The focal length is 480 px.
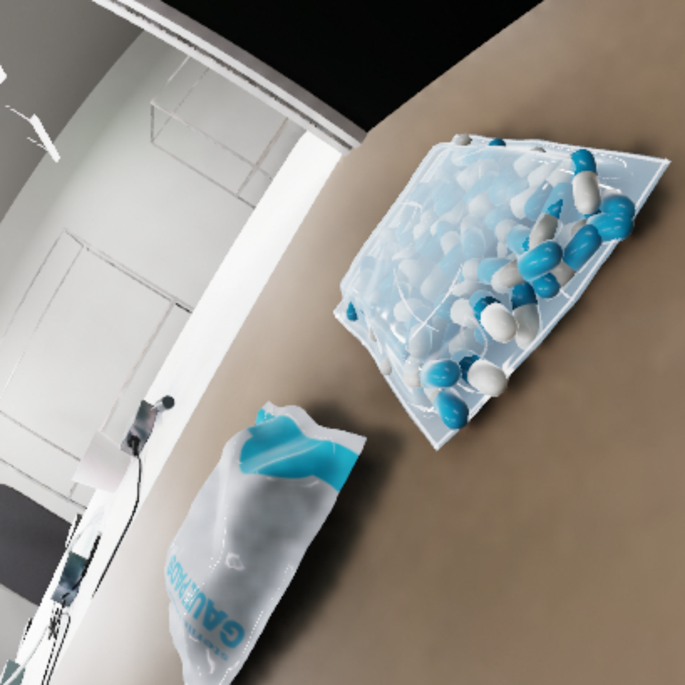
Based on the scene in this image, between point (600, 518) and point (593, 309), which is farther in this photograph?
point (593, 309)

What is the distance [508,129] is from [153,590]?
303mm

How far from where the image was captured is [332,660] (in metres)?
0.10

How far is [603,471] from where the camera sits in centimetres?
7.3

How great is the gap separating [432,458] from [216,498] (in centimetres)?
8.8

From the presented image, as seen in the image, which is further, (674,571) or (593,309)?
(593,309)

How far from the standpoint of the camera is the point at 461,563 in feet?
0.29

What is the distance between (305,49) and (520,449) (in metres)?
0.35

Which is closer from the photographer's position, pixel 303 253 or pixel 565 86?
pixel 565 86

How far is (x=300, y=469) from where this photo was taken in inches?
5.50

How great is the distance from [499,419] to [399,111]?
1.006 ft

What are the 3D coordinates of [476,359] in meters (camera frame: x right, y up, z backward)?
(0.032, -0.004, -0.110)

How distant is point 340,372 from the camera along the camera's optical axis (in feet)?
0.62

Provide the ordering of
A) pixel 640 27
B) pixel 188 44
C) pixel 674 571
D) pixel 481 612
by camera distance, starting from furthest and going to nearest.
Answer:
pixel 188 44
pixel 640 27
pixel 481 612
pixel 674 571

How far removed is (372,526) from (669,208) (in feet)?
0.34

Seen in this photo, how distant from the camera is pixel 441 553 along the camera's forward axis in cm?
9.5

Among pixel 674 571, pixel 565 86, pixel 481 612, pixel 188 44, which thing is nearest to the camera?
pixel 674 571

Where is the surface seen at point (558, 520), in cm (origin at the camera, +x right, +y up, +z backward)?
(3.9, -3.2, -7.6)

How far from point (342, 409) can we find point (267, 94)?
334mm

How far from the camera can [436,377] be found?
0.11m

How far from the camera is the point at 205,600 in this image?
5.24 inches

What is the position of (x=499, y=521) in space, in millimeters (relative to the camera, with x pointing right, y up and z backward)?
(31, -36, -87)

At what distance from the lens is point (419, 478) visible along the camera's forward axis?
0.380 ft
